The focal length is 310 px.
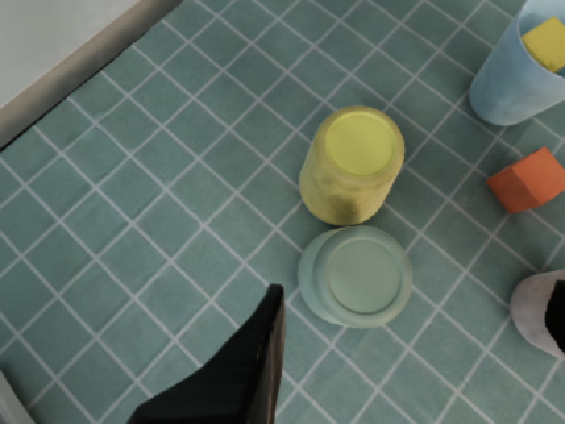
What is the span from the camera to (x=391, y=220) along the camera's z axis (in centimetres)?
25.7

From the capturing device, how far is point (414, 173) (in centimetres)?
26.4

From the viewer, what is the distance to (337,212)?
0.23 meters

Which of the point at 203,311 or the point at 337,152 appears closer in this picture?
the point at 337,152

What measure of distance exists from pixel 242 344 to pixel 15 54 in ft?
1.27

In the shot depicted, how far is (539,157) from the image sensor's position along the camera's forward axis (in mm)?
225

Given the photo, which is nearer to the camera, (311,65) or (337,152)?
(337,152)

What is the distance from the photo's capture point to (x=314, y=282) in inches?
6.85

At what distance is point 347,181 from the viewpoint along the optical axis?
0.18 meters

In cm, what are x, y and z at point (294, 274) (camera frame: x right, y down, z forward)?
(1.0, 5.1, 25.3)

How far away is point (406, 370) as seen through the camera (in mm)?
234

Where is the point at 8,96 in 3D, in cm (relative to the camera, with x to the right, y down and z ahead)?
(-25.4, -10.8, 30.3)

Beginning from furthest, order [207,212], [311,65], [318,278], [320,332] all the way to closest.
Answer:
[311,65] > [207,212] > [320,332] > [318,278]

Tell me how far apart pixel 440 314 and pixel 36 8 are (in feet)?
1.56

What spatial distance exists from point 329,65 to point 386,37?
65 mm

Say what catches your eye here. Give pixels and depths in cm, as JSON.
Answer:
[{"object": "orange block", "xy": [540, 179], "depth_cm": 22.1}, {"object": "yellow cup", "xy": [337, 188], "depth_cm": 19.1}, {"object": "green cup", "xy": [352, 274], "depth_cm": 17.1}]

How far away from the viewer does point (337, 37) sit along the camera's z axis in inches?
11.68

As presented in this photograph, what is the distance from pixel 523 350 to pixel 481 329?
35 millimetres
